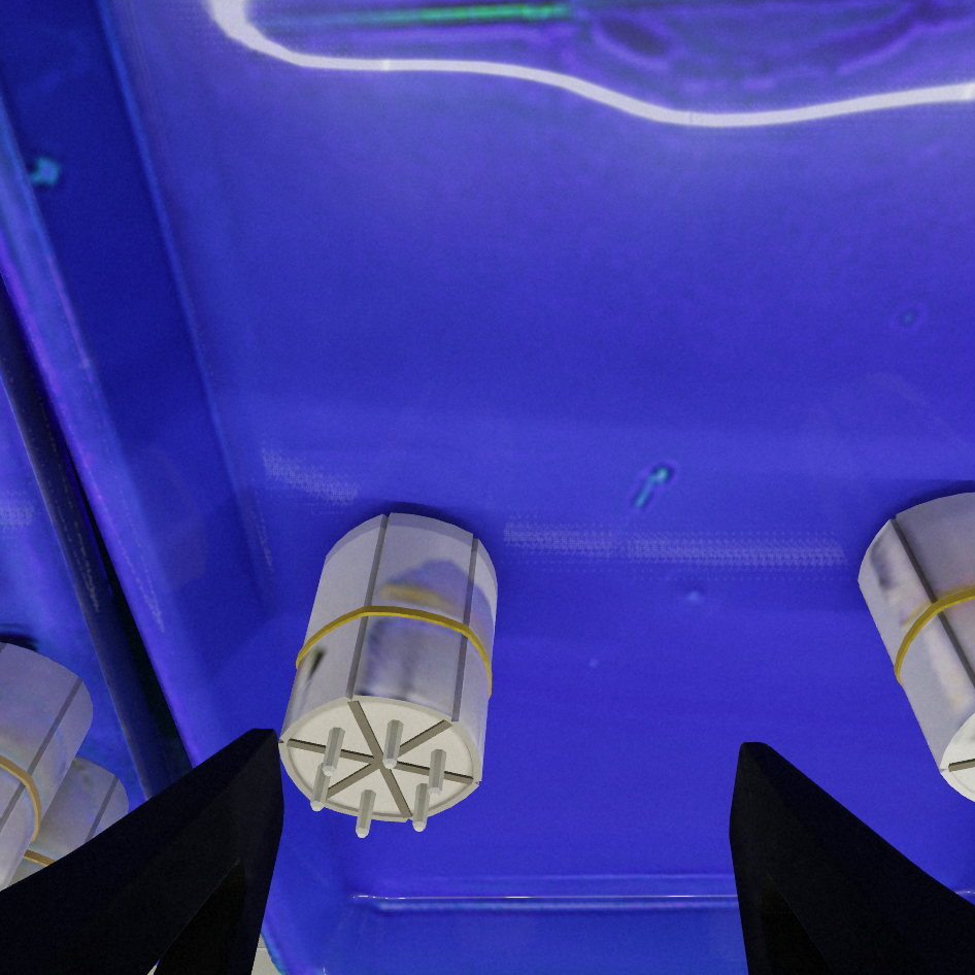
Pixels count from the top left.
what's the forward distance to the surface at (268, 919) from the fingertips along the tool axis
4.3 inches
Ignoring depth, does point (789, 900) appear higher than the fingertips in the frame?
no
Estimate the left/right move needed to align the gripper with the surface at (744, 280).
1.7 inches right
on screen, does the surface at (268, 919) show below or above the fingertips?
below
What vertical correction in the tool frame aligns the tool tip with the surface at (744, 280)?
1.6 inches up
